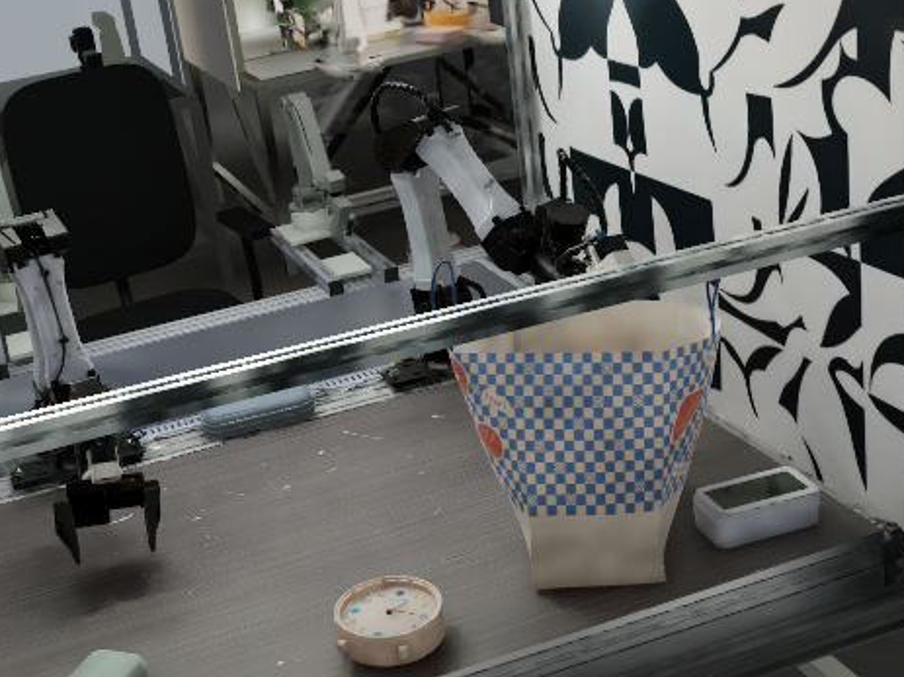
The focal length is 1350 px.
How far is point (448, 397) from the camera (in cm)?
211.4
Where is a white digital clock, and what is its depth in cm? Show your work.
Location: (752, 516)
Edge pixels: (696, 522), (819, 490)
Span in the image = √((819 - 696)² + (522 - 490)²) = 127 px
Physical span ≈ 14.7 cm
Distance = focal length · physical span / span in the image = 1350 · 14.7 / 127 = 156.3 cm
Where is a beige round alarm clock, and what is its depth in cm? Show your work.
Location: (377, 605)
Edge pixels: (333, 620), (445, 620)
Span in the image = 445 - 333 = 112 px
Physical span ≈ 12.5 cm
Distance = focal length · physical span / span in the image = 1350 · 12.5 / 112 = 150.7 cm
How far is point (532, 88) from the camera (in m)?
2.366
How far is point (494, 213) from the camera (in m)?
1.945
